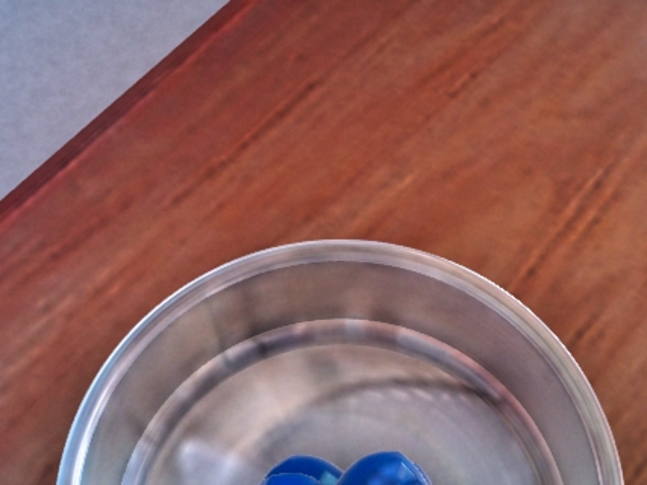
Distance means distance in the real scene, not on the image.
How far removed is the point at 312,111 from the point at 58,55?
2.770 feet

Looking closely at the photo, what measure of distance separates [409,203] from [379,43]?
0.05m

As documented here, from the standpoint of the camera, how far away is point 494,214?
0.844 feet

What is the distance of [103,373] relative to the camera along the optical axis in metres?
0.21

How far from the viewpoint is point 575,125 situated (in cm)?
26.8

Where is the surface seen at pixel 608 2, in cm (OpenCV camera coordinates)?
(7.1, -6.0, 28.4)

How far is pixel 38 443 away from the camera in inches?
9.30

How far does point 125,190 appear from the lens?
0.865 ft

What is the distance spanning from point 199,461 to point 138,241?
0.178 ft

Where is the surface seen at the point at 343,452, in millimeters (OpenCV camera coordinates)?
(4, 42, 230)

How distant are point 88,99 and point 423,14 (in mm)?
799

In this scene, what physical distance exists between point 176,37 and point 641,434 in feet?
2.93

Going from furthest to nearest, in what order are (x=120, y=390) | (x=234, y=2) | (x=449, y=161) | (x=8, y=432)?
(x=234, y=2)
(x=449, y=161)
(x=8, y=432)
(x=120, y=390)

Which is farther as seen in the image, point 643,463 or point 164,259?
point 164,259

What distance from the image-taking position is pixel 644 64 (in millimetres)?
275

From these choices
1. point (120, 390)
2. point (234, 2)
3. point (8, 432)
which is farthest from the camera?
point (234, 2)

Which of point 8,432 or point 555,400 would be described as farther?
point 8,432

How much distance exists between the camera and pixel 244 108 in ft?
0.90

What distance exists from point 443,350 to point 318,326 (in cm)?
2.7

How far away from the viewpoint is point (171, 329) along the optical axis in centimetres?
21.8

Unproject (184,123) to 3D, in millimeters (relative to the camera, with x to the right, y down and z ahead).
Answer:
(-33, -28, 272)

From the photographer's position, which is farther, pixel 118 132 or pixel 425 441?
pixel 118 132

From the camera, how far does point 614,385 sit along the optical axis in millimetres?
238
